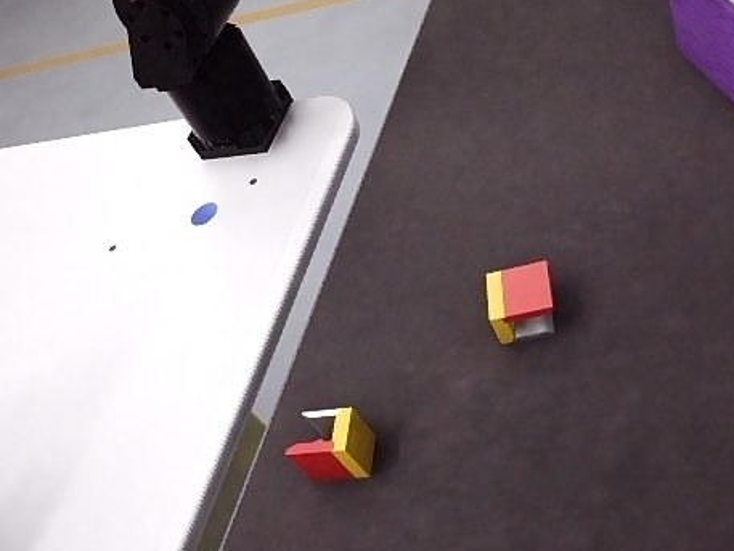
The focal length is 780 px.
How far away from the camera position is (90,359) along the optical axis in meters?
0.449

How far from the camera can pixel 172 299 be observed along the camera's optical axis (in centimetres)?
45.2

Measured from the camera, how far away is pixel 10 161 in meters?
0.654

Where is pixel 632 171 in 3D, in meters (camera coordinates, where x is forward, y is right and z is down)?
(0.383, 0.132, -0.052)

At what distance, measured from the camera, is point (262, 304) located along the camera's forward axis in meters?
0.418

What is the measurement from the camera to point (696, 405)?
29.9 cm

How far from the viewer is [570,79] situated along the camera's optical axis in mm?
444

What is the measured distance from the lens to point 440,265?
1.303ft

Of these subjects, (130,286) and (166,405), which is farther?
(130,286)

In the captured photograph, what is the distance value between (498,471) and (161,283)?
241mm

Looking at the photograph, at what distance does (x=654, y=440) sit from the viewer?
0.977 ft

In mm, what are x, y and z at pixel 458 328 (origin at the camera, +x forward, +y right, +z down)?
(368, 43, 25)

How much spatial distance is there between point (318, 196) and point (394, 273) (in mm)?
80

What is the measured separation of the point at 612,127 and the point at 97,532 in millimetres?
323

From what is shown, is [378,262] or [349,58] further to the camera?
[349,58]

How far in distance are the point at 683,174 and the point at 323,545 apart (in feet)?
0.775

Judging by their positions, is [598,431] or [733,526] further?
[598,431]

